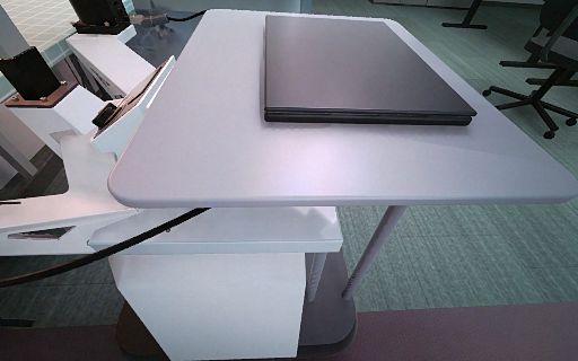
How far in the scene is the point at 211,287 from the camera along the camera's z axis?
1.351 ft

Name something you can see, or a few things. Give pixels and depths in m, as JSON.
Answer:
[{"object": "laptop computer", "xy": [385, 65], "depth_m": 0.331}]

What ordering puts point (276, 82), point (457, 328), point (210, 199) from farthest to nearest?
point (457, 328)
point (276, 82)
point (210, 199)

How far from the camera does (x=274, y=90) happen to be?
0.874 ft

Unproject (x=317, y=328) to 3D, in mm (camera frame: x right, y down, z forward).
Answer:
(80, 412, 680)

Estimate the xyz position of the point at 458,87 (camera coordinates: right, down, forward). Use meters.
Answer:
(0.239, -0.131, 0.344)

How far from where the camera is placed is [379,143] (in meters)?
0.246

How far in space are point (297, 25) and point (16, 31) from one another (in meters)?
0.394

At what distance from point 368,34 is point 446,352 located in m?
0.999

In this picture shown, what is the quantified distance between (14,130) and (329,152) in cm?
170.6

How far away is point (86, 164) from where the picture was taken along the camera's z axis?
0.358 metres

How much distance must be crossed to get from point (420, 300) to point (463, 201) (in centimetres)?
91.7

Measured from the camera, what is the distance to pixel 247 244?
1.065ft

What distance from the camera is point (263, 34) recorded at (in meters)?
0.438

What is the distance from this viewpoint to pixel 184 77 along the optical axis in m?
0.313

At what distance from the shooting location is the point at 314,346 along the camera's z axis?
0.659m

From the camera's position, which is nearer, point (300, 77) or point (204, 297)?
point (300, 77)

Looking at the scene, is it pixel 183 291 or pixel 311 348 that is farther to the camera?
pixel 311 348
